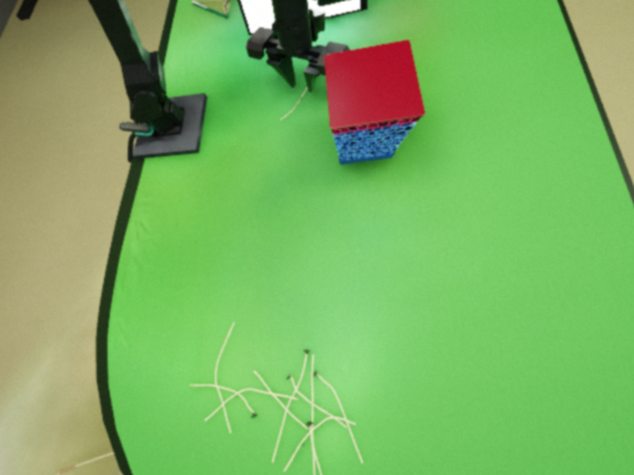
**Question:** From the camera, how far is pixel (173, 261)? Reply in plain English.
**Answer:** The distance from the camera to pixel (173, 261) is 60.1 cm.

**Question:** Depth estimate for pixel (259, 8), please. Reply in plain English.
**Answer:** The range from the camera to pixel (259, 8) is 65.9 cm.

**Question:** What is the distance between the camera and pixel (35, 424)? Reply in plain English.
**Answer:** Along the camera's viewing axis, pixel (35, 424) is 133.9 cm out.

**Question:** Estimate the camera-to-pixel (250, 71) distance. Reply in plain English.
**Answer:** Measured from the camera, pixel (250, 71) is 70.5 cm away.

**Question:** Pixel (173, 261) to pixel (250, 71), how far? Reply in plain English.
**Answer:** The real-world distance between pixel (173, 261) and pixel (250, 71) is approximately 43.5 cm.

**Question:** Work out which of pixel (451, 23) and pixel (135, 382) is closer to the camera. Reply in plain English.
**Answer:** For pixel (451, 23) versus pixel (135, 382), closer to the camera is pixel (135, 382).

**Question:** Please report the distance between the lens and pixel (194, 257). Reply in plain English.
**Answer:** Along the camera's viewing axis, pixel (194, 257) is 59.6 cm out.

